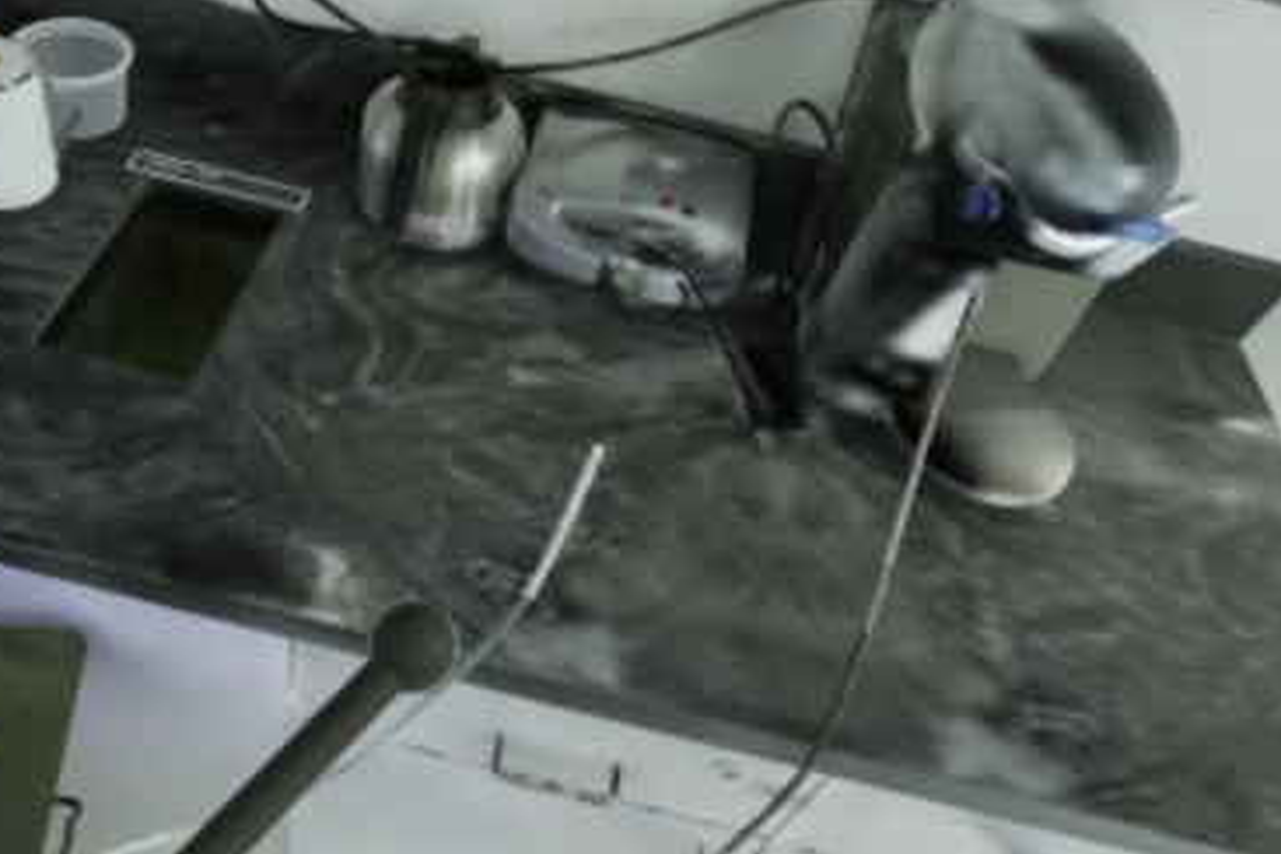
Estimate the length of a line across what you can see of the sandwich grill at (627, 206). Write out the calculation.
Actual size ≈ 22.6 cm
Edge pixels: (518, 179), (744, 236)
Apparent size = √((744 − 518)² + (236 − 179)²) = 233 px
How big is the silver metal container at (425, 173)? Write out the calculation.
Actual size ≈ 16.4 cm
Edge pixels: (425, 251), (451, 87)
Apparent size = √((451 − 425)² + (251 − 87)²) = 166 px
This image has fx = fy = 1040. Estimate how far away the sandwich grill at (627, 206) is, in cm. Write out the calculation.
Depth = focal length × actual size ÷ apparent size = 1040 × 22.6 ÷ 233 = 100.9 cm
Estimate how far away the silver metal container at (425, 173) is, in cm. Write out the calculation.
Depth = focal length × actual size ÷ apparent size = 1040 × 16.4 ÷ 166 = 102.7 cm
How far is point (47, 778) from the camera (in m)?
0.751
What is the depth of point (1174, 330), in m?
1.147
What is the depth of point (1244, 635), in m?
0.866
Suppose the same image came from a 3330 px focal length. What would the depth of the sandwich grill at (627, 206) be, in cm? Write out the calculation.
Depth = focal length × actual size ÷ apparent size = 3330 × 22.6 ÷ 233 = 323.0 cm
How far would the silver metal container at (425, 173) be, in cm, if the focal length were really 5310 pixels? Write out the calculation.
Depth = focal length × actual size ÷ apparent size = 5310 × 16.4 ÷ 166 = 524.6 cm
